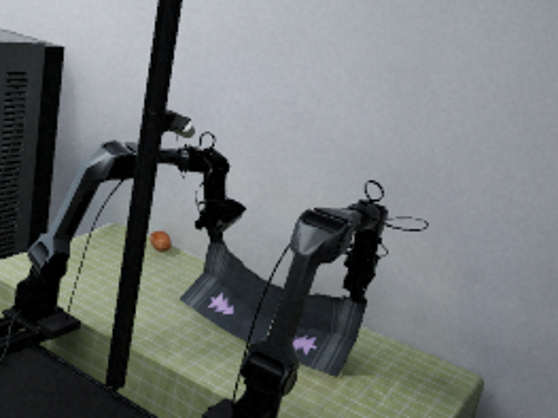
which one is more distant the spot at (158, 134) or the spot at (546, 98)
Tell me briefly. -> My answer is the spot at (546, 98).
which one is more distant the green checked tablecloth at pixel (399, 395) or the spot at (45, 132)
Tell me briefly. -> My answer is the spot at (45, 132).
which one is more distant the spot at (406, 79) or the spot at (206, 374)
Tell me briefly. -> My answer is the spot at (406, 79).
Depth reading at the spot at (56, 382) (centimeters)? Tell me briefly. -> Roughly 140 centimetres from the viewpoint.
